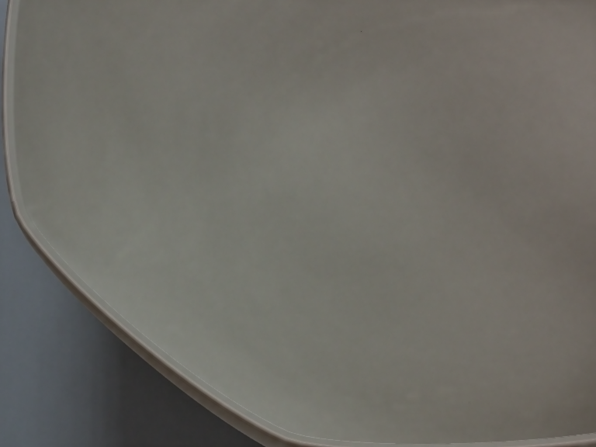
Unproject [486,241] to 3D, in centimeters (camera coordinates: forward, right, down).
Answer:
(84.4, 6.7, 0.7)

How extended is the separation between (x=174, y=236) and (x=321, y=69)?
0.094 m

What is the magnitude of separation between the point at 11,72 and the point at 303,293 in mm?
131

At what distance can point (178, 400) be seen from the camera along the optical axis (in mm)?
820

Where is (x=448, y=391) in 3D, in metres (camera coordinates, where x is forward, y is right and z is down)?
(0.807, 0.051, 0.057)

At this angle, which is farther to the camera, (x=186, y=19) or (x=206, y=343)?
(x=186, y=19)

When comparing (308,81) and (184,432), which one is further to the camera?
(308,81)

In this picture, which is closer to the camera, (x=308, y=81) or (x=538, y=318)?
(x=538, y=318)

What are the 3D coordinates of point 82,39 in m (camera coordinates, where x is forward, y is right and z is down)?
(0.844, -0.077, -0.065)

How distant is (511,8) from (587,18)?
2.9 centimetres

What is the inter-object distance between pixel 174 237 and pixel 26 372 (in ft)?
0.229

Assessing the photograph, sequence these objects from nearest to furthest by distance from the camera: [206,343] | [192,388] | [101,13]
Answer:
[192,388] → [206,343] → [101,13]

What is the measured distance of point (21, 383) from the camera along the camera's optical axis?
2.712ft

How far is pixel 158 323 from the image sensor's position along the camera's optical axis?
0.796 meters

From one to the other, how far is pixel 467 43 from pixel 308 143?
0.241 ft

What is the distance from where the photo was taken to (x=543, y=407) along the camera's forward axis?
2.610 feet

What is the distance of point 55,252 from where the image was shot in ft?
2.463

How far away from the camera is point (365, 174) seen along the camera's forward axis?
0.861 meters

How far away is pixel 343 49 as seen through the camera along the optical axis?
88.9cm

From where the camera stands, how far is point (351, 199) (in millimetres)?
855

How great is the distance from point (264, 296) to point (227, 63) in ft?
0.325

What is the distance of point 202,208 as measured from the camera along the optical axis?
84.9 cm

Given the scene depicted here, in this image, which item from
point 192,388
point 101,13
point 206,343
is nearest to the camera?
point 192,388
